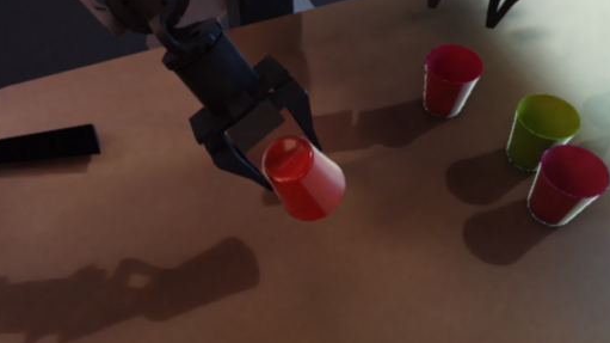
- depth check: the red cup at pixel (302, 184) beyond the green cup at pixel (534, 138)? Write 1 for yes and 0 for no.
- 0
- Estimate how far from the lens the crimson cup at pixel (456, 69) is. I need it in metres.
- About 0.776 m
- What's the distance to the magenta cup at pixel (575, 173) from the camera position? I need it in metres.
- About 0.666 m
- Estimate depth: point (456, 129). I need it in metres.
- About 0.768 m
